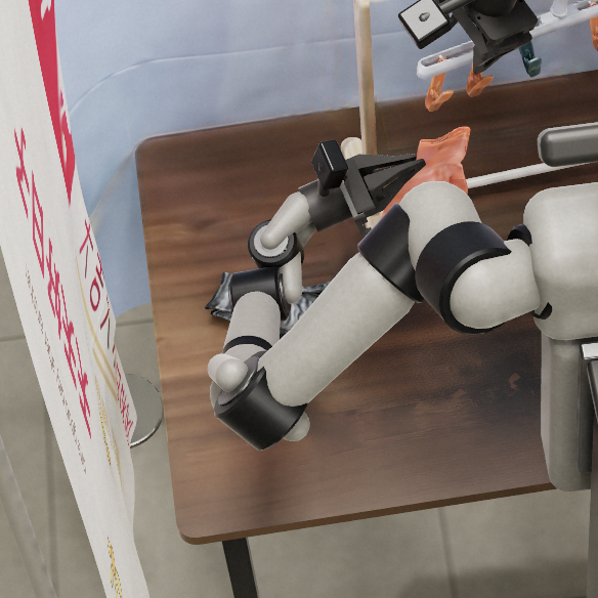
(1) am i right that the point at (571, 366) is further from camera than the point at (572, 7)
Solution: nope
(2) Estimate how far from the lens the white plastic hanger at pixel (578, 11) is. Give it in m. Digits only.
Solution: 2.71
(3) What's the difference between how far the point at (577, 577) is and how far the wooden drying rack at pixel (362, 33) is from the camera in m? Digits only.
Solution: 0.88
(4) Judging from the image, how far is the white plastic hanger at pixel (578, 11) from the wooden drying rack at pixel (362, 33) in m? Digits only.
Solution: 0.26
(5) What's the z-distance of the point at (447, 375) from the camera in m? Digits only.
Solution: 2.88
(6) distance from camera to the point at (354, 499) in m? Digits only.
Solution: 2.79
(7) In terms of distance from the camera, by what margin does the point at (422, 516) exceed the point at (570, 367) in m? Digits only.
Solution: 1.27
